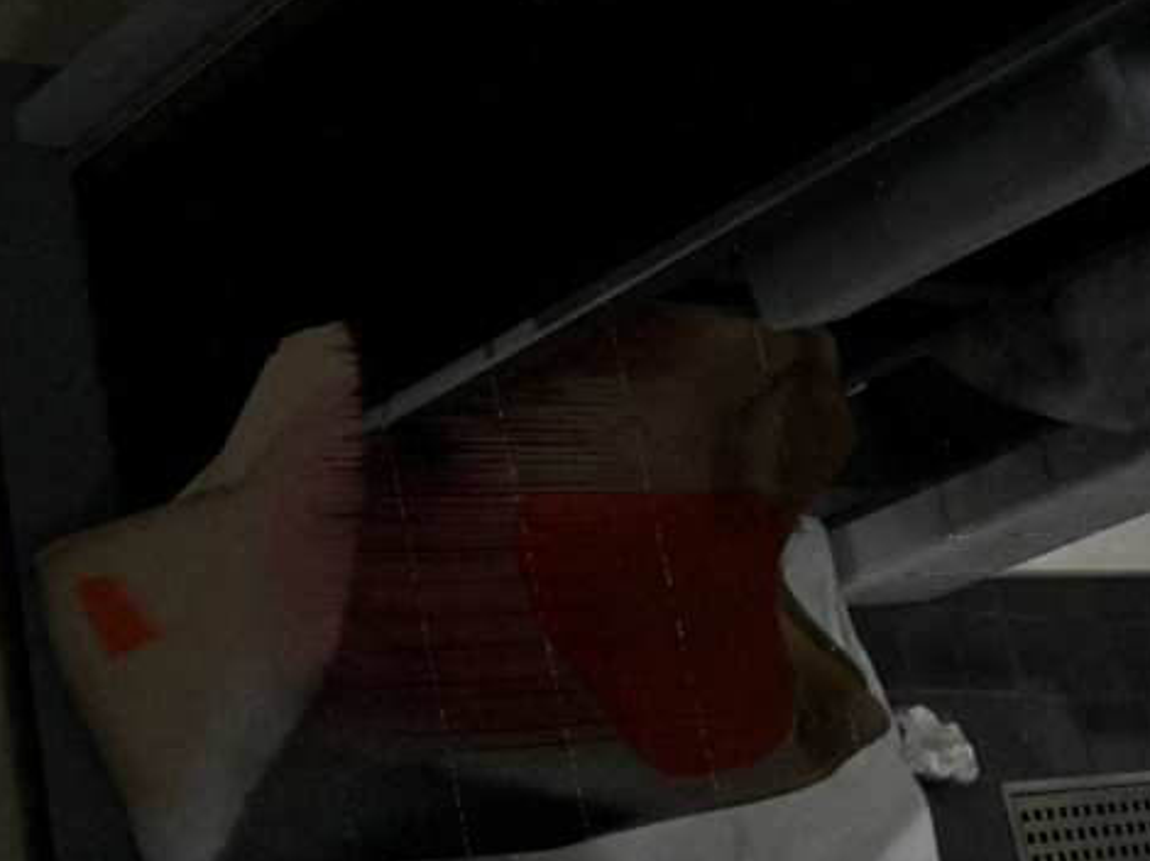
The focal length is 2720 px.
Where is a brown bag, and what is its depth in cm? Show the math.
Position in the image: (209, 607)
Edges: (434, 413), (486, 855)
Apparent span = √((486 − 434)² + (855 − 413)²) = 445 px
True span ≈ 19.8 cm
Distance = focal length × true span ÷ apparent span = 2720 × 19.8 ÷ 445 = 121.0 cm
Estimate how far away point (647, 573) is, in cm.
115.7
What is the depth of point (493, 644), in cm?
118.1
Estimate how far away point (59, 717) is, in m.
1.283
